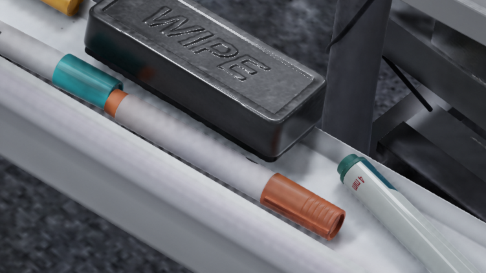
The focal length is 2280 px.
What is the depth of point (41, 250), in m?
2.102
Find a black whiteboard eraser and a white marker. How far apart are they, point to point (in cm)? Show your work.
Black whiteboard eraser: pixel (274, 106), depth ~ 116.5 cm
White marker: pixel (31, 55), depth ~ 120.7 cm
Gap in the image plane ~ 13.2 cm
Depth gap = 120.7 - 116.5 = 4.2 cm
Total distance = sqrt(gap in the image plane**2 + depth gap**2) = sqrt(13.2**2 + 4.2**2) = 13.9 cm
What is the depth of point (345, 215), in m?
1.160
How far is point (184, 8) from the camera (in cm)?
121.1
